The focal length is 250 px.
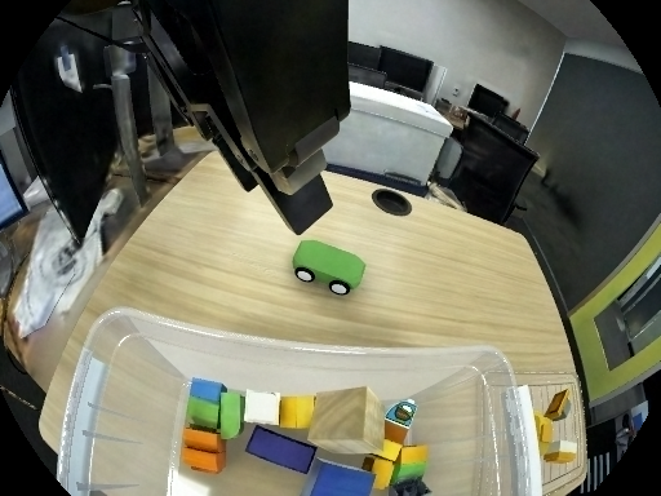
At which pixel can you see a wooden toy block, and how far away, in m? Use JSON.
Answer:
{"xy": [340, 426], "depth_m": 0.162}

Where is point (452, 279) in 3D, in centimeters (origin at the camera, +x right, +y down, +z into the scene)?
(21.9, 5.7, 40.5)

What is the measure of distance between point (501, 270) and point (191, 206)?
64.8 centimetres

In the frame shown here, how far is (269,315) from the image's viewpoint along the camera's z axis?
0.300 meters

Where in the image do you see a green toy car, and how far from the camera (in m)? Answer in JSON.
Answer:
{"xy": [341, 265], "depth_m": 0.331}

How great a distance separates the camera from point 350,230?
43.8cm

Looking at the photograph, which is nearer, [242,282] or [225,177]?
[242,282]

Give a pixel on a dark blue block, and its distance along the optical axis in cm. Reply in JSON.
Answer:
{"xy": [302, 456], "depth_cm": 17.4}

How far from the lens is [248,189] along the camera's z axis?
5.17 inches

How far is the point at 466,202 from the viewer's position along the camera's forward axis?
1253 millimetres

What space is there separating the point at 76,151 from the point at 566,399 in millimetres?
918

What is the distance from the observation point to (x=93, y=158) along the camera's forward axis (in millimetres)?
292

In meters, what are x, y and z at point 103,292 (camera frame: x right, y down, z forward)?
(-0.333, 0.065, 0.251)

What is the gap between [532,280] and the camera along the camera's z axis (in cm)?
45.5

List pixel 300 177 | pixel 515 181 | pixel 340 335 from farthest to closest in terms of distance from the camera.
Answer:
pixel 515 181, pixel 340 335, pixel 300 177

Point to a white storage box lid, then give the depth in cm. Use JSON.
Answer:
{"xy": [390, 105], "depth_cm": 62.0}

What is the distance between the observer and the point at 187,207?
1.311ft

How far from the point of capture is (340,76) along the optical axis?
0.145 ft

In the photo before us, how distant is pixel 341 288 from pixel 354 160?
1.844 ft

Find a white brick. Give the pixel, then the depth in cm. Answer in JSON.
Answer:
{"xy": [256, 408], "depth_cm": 18.4}

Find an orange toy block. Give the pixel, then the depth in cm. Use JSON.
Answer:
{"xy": [213, 450], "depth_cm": 14.8}

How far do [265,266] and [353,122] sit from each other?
54.2 centimetres

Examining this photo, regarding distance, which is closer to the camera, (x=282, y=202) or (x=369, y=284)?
(x=282, y=202)
